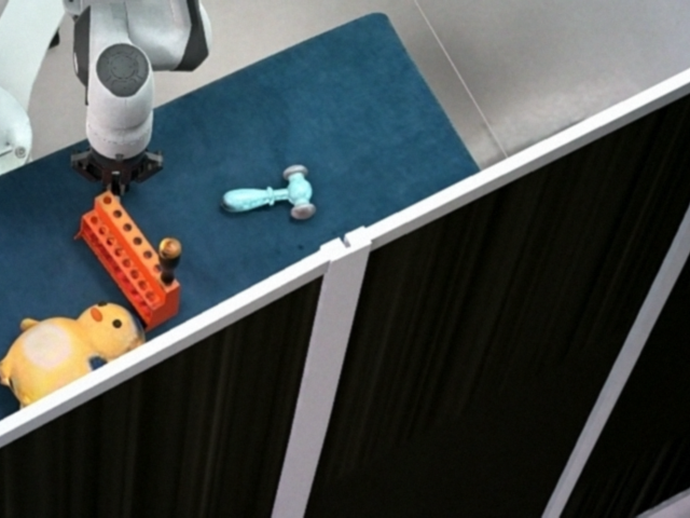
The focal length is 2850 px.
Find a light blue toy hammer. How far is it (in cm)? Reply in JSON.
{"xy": [257, 198], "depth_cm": 399.3}
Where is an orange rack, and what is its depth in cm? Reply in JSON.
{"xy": [129, 259], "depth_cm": 390.2}
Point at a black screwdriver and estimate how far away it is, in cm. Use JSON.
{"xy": [171, 249], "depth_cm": 375.2}
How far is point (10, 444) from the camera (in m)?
2.745
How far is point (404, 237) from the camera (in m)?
2.879
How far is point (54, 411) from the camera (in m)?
2.727
